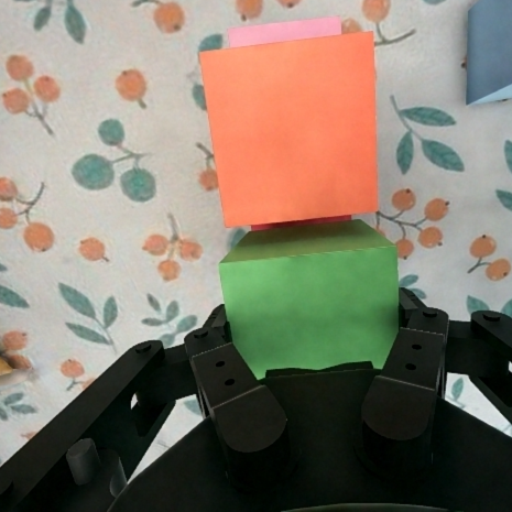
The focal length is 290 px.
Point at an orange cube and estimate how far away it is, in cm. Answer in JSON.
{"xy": [296, 156], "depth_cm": 12.4}
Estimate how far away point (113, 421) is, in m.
0.08
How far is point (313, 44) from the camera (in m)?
0.11
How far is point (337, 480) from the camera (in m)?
0.05
